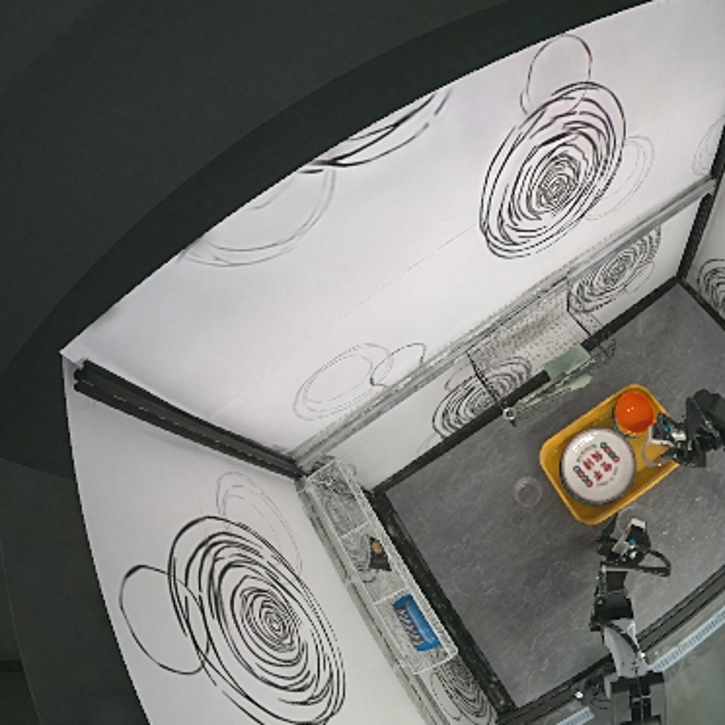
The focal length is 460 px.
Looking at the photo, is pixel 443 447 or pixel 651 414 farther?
pixel 443 447

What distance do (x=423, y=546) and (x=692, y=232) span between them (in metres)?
1.162

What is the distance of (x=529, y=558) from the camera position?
3.347ft

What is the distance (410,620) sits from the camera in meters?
0.738

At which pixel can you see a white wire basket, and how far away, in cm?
(427, 609), 74.4 cm

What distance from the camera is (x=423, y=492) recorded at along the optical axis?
1.201 metres

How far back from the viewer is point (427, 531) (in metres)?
1.151

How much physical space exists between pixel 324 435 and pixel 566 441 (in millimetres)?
645

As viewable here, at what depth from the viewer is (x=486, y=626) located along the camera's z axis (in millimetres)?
986

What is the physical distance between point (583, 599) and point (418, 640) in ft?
1.632

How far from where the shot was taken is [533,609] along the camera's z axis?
0.961 m

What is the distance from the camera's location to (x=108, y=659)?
472mm

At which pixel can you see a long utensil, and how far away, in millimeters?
(534, 400), 789 millimeters

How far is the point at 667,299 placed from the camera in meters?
1.145

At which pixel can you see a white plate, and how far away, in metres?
[593,478], 1.016 metres

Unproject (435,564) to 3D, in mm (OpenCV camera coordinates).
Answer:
(186, 531, 1105)

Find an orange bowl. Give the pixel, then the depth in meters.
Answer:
(642, 418), 1.014 meters

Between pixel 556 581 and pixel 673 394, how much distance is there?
1.972ft

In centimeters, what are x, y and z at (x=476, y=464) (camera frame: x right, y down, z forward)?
(30.6, 27.5, 117.7)

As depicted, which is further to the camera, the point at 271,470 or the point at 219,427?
the point at 271,470
